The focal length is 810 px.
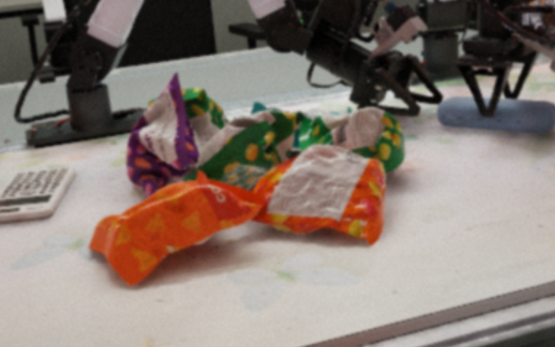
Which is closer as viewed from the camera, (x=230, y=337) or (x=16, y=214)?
(x=230, y=337)

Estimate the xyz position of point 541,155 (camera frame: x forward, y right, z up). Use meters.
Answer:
(0.955, 0.315, 0.021)

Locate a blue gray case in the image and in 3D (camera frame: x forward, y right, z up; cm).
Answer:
(536, 120), at (102.2, 33.1, 6.7)

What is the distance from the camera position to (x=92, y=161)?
110.3 centimetres

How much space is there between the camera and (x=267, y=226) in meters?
0.824

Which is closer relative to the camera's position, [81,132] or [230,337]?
[230,337]

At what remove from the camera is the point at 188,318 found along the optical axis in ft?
2.144

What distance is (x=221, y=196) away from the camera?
0.762 metres

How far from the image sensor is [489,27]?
101.3 cm

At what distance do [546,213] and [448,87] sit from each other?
0.572m

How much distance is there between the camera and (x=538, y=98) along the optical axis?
1.207 metres

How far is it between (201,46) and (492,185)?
206.4cm

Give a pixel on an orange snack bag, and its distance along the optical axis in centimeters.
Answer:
(132, 237), 73.5 centimeters

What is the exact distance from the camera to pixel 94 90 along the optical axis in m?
1.213

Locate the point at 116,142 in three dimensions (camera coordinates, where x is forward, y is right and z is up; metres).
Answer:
(1.186, -0.236, 0.045)

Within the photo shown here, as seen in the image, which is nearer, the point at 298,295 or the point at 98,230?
the point at 298,295

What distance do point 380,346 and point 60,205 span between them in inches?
18.95

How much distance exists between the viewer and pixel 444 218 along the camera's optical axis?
0.799m

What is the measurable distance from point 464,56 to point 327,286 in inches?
18.26
